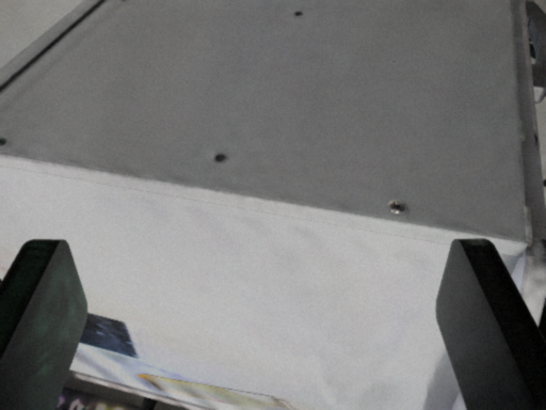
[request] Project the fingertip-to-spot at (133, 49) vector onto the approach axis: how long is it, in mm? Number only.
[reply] 228
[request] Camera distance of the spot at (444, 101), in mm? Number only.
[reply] 263
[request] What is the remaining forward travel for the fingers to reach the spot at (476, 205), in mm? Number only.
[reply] 85
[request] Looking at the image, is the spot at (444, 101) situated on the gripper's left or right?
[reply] right
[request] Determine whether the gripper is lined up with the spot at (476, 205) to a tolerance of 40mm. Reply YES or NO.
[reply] NO
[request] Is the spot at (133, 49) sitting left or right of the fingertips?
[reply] left
